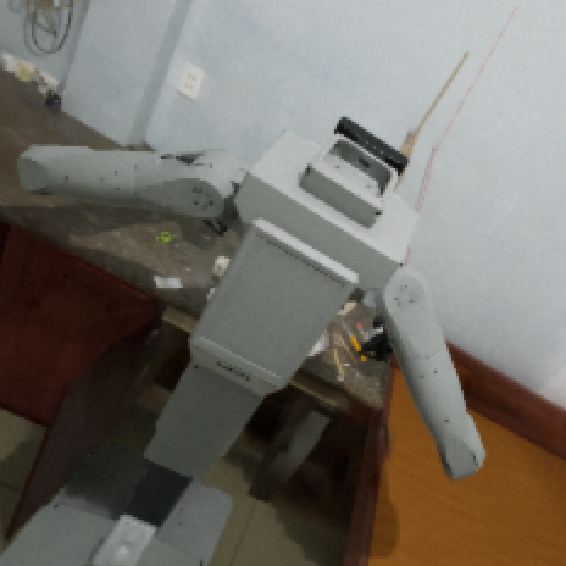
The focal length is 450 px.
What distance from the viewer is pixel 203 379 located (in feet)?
3.75

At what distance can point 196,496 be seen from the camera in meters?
1.76

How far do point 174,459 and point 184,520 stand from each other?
0.49 meters

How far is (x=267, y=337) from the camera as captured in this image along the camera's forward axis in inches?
31.73

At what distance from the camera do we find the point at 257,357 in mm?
834

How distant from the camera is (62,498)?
163.6cm

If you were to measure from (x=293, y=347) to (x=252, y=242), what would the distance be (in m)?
0.20

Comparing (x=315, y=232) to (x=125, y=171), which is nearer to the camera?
(x=315, y=232)

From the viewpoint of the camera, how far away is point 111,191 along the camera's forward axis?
1.01m

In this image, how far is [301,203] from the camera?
670 millimetres

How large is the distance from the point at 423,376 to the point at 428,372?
16 mm

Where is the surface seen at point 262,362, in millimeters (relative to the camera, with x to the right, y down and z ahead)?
(-30, 136, 837)

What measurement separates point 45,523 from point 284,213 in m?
1.21

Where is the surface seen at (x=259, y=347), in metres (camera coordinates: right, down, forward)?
(-0.033, 0.108, 0.821)

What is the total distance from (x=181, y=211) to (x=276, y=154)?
31.5cm

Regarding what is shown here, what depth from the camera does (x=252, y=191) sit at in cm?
68.4

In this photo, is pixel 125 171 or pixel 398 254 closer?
pixel 398 254

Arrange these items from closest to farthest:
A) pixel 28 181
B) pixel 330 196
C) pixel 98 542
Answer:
pixel 330 196 < pixel 28 181 < pixel 98 542

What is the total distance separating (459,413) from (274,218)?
59.6 cm

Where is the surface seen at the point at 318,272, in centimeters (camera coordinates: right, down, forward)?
(5.5, -1.7, 71.1)

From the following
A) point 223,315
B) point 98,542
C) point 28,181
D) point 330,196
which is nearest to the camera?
point 330,196

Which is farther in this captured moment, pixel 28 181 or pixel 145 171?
pixel 28 181

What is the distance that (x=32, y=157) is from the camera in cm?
112.3
